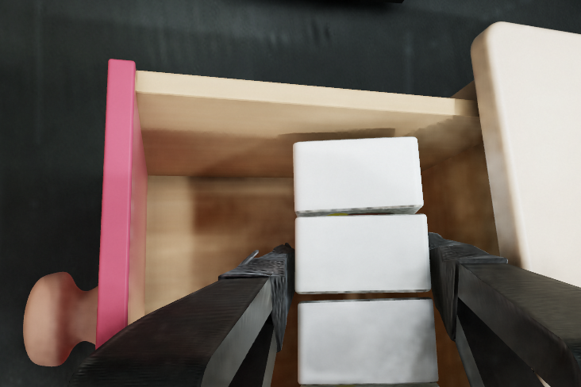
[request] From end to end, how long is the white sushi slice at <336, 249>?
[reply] around 3.7 cm
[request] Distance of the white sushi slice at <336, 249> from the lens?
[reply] around 13.0 cm
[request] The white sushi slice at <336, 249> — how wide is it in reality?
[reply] around 2.1 cm
